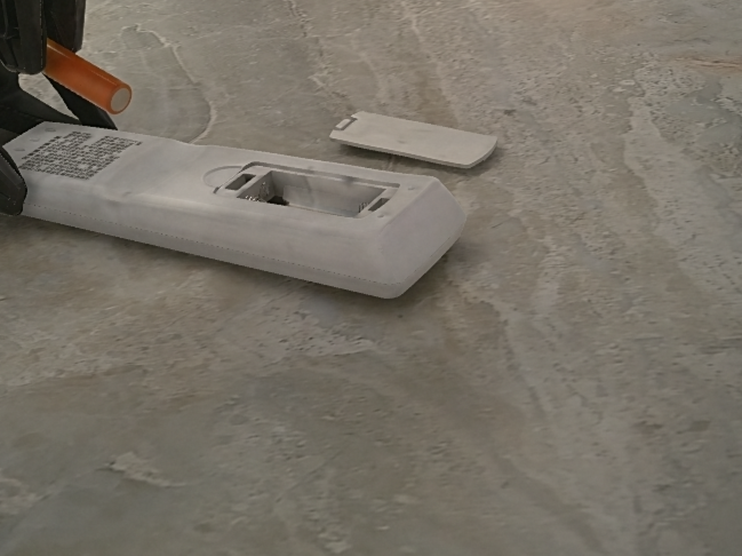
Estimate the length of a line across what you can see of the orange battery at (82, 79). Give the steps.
True size ≈ 1.0 cm
Edges: (75, 92), (92, 64)
Apparent size = √((92 − 75)² + (92 − 64)²) = 33 px
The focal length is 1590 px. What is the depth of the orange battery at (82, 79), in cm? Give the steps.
Distance = focal length × true size / apparent size = 1590 × 1.0 / 33 = 48.2 cm
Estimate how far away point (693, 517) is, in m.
0.387
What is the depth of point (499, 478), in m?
0.408
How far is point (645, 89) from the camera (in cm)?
61.8
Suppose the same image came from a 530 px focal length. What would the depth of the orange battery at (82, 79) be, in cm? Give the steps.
Distance = focal length × true size / apparent size = 530 × 1.0 / 33 = 16.1 cm
